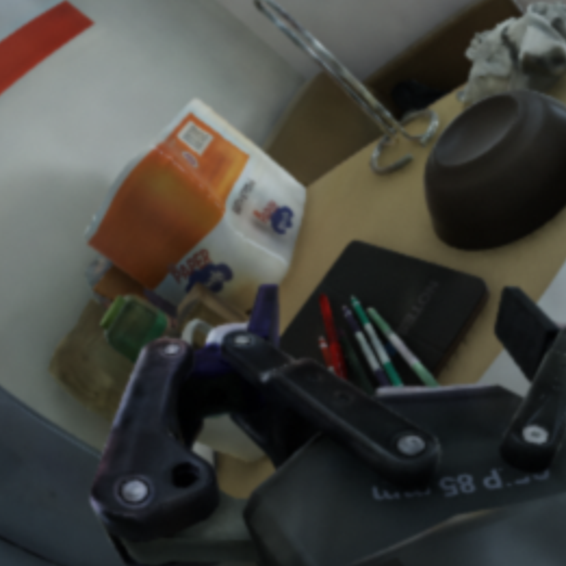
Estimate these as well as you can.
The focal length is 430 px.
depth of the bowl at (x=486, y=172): 31.7 centimeters
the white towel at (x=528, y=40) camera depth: 35.3 centimeters
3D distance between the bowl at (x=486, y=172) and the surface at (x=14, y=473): 42.8 centimeters
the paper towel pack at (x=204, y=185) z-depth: 59.0 centimeters
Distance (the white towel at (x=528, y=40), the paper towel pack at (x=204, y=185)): 46.1 centimeters
